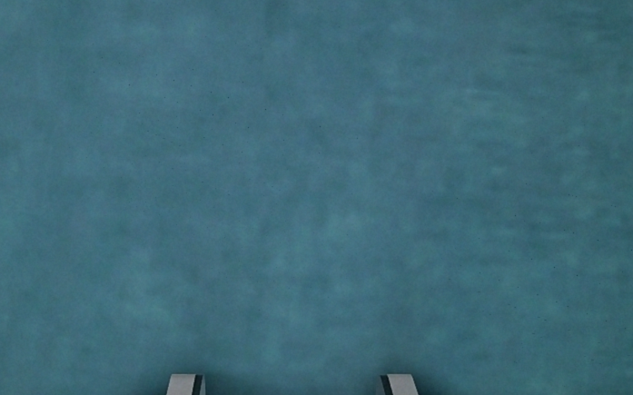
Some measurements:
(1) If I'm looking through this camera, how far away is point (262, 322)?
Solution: 17.9 cm
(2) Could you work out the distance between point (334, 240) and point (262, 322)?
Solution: 2.5 cm
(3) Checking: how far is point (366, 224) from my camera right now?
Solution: 17.9 cm
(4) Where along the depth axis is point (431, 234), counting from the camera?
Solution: 18.0 cm
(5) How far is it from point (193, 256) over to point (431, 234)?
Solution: 5.5 cm
